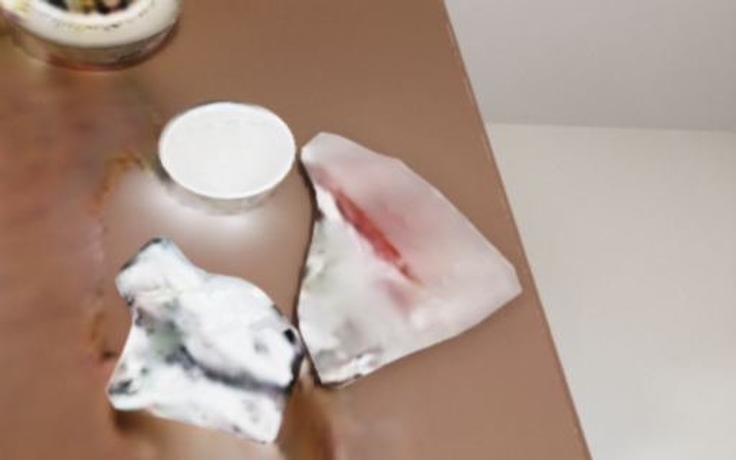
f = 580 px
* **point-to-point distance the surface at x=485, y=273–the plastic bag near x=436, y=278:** 5 centimetres.
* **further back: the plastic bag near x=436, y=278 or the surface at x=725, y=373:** The surface at x=725, y=373.
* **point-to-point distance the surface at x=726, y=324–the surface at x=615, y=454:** 54 centimetres.
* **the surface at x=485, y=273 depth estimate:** 57 centimetres.
